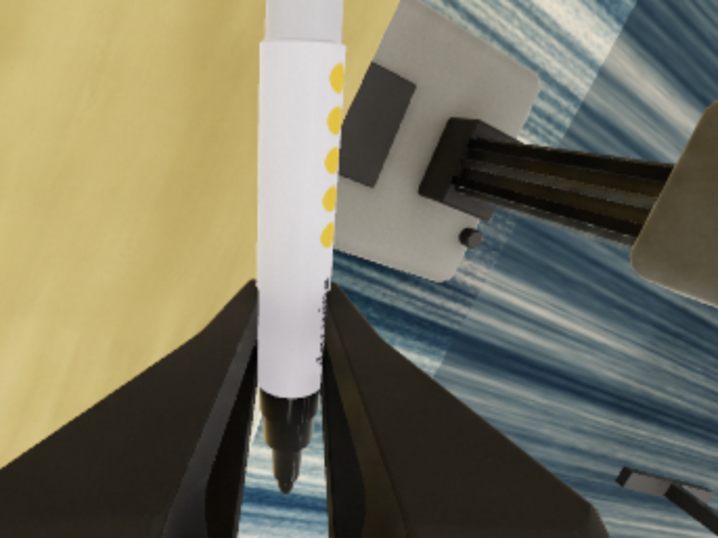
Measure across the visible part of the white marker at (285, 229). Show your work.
Real size ≈ 1.6 cm
Edges: (257, 229), (334, 231)
Size in the image = √((334 − 257)² + (231 − 229)²) = 77 px
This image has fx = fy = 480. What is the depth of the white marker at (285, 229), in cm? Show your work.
Depth = focal length × real size ÷ size in the image = 480 × 1.6 ÷ 77 = 10.0 cm
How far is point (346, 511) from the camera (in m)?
0.089
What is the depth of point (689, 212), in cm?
39.3
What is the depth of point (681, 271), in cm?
38.7
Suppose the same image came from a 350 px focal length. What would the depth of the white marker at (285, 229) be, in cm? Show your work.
Depth = focal length × real size ÷ size in the image = 350 × 1.6 ÷ 77 = 7.3 cm
